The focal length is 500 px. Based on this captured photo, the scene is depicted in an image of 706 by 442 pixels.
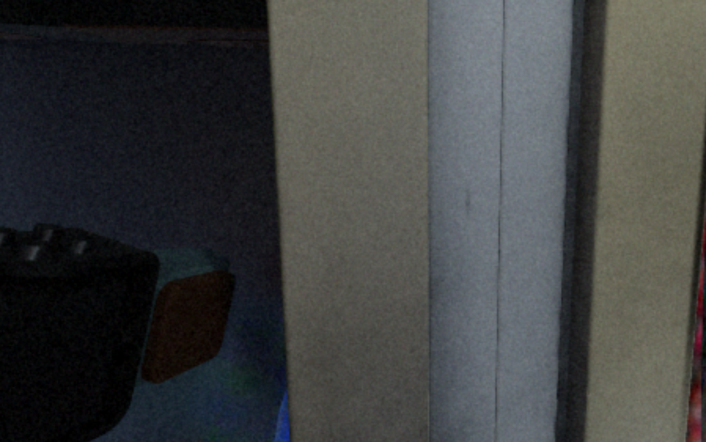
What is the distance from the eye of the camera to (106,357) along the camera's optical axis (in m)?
0.091

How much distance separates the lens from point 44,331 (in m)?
0.080

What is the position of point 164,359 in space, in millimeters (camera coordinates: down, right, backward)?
(24, -31, -100)

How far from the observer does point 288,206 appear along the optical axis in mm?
79

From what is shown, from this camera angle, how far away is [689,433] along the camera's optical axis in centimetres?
13.1

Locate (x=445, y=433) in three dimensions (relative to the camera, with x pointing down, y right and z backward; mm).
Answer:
(40, 20, -100)

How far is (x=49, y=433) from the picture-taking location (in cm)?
8.6

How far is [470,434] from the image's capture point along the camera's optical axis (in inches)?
3.95

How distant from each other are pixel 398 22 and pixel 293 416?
0.065 m

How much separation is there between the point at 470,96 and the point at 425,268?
3.0cm

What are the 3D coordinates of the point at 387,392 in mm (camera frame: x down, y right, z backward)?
(28, 8, -89)

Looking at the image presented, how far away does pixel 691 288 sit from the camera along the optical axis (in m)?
0.088

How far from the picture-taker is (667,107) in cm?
7.8

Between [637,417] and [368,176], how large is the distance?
72mm

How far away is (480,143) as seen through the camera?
0.278 feet
